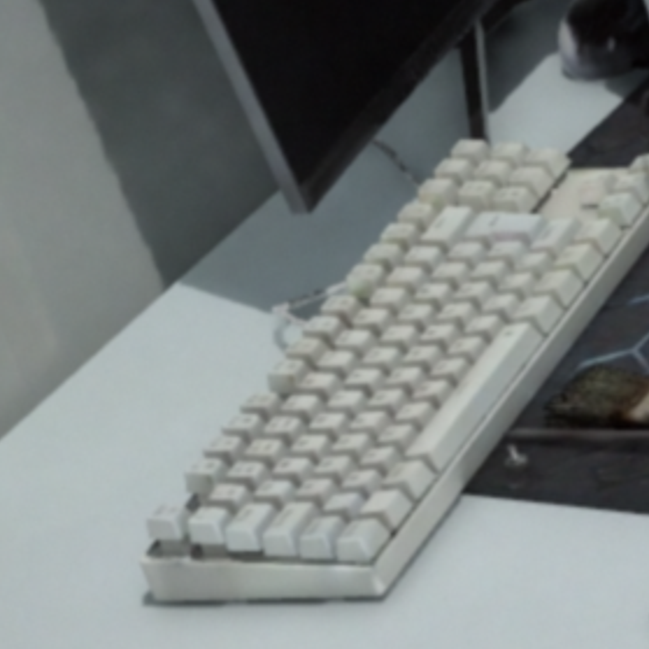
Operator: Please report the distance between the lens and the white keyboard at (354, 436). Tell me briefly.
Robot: Approximately 2.73 metres.
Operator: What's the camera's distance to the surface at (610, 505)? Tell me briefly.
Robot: 2.66 metres.
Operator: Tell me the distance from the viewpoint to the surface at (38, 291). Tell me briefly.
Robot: 2.97 metres or so.
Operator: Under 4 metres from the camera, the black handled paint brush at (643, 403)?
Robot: Yes
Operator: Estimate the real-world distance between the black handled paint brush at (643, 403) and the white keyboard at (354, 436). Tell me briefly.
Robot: Somewhere around 0.14 metres.
